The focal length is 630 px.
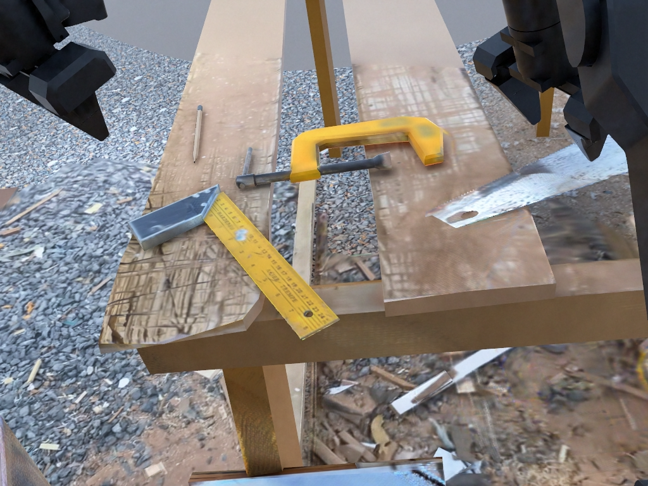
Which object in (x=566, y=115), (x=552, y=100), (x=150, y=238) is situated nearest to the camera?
(x=566, y=115)

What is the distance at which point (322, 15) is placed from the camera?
2.083 m

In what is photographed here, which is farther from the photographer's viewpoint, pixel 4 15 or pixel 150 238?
pixel 150 238

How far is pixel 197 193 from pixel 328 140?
0.177 metres

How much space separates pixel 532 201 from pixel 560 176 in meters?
0.053

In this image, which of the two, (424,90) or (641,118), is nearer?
(641,118)

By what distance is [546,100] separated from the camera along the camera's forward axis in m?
2.241

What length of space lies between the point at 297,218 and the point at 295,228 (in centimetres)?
5.3

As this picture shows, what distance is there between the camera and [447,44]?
991mm

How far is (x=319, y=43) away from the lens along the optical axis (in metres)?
2.128

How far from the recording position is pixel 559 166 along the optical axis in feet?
2.279

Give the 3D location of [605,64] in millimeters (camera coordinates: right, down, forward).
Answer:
(129, -82, 289)

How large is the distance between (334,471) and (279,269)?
33.8 centimetres

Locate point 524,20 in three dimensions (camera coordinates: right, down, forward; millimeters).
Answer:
(174, -193, 545)

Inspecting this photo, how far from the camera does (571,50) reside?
31.6 centimetres

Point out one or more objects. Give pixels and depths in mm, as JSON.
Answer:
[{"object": "yellow clamp", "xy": [349, 135], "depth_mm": 788}, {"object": "hand saw", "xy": [556, 173], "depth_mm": 687}]

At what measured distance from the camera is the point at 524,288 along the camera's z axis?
0.576 metres

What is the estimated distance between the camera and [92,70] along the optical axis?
0.508m
